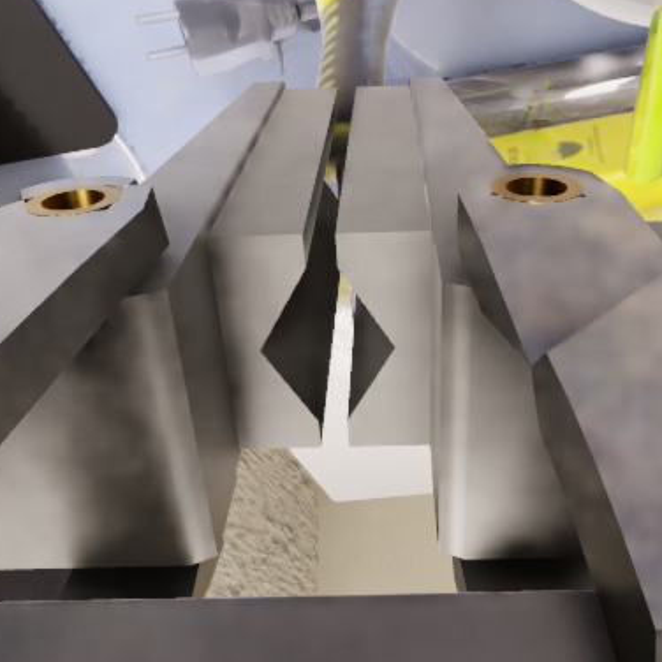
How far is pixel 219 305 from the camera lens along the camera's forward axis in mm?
63

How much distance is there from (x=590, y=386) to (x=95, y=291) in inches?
1.09

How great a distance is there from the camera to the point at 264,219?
0.207 ft

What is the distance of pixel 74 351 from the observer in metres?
0.041

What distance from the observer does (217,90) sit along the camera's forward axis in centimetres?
40.1

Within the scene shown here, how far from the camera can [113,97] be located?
40.7 cm

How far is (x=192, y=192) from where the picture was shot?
6.7 cm

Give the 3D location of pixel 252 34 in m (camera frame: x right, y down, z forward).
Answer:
(-0.031, -0.120, 0.310)

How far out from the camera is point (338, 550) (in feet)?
5.191

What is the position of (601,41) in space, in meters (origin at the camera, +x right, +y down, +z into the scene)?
(0.134, -0.143, 0.368)

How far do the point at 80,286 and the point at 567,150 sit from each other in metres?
0.348

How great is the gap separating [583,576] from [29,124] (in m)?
0.421

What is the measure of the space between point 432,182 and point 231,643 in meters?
0.049

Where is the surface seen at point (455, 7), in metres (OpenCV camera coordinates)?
(0.059, -0.152, 0.354)

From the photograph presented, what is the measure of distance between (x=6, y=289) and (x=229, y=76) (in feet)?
1.239

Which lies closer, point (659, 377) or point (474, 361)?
point (659, 377)

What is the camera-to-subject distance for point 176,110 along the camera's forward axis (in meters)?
0.413

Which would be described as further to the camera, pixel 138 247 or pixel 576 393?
pixel 138 247

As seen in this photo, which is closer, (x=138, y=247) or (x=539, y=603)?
(x=539, y=603)

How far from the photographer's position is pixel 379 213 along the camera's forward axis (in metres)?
0.063
